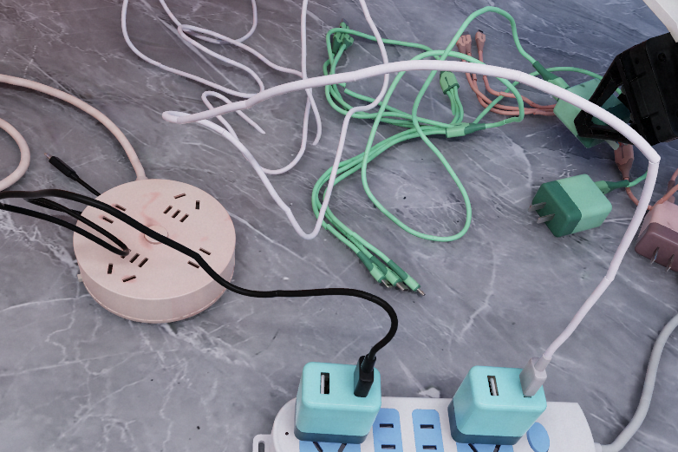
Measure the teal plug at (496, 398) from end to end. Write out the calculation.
Real span ≈ 5.1 cm
Endpoints: (452, 398), (545, 398)
Apparent span = 545 − 452 = 93 px
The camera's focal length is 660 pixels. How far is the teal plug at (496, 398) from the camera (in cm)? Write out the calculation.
Depth = focal length × real span ÷ apparent span = 660 × 5.1 ÷ 93 = 36.2 cm
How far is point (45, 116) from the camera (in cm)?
50.4
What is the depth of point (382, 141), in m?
0.54
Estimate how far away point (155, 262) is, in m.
0.41
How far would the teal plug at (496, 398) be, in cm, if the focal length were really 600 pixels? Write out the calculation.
Depth = focal length × real span ÷ apparent span = 600 × 5.1 ÷ 93 = 32.9 cm
